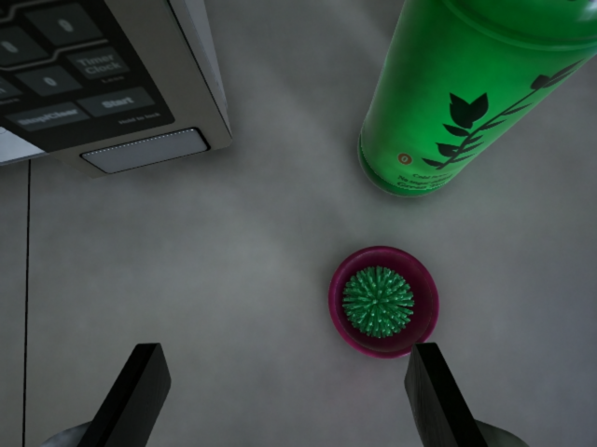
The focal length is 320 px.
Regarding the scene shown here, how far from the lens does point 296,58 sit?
251 mm

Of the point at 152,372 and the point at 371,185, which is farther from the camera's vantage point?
the point at 371,185

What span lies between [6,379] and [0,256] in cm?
8.0

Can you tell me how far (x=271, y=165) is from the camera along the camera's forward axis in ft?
0.758

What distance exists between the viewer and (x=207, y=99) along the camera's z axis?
153mm

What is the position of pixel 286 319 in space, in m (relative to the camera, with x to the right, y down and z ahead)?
(-0.007, 0.062, 0.206)

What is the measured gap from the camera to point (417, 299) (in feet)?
0.630

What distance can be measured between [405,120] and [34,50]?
0.463ft

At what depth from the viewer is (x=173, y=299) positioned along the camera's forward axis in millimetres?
211

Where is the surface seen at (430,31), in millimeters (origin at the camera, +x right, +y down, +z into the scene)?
(42, -61, 102)

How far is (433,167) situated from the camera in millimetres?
165

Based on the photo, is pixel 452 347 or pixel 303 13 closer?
pixel 452 347

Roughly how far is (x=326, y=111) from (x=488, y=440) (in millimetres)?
213

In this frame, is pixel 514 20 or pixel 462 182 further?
pixel 462 182

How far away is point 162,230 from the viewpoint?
0.222 meters

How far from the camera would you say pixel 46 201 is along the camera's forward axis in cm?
22.9

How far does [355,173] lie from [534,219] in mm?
123
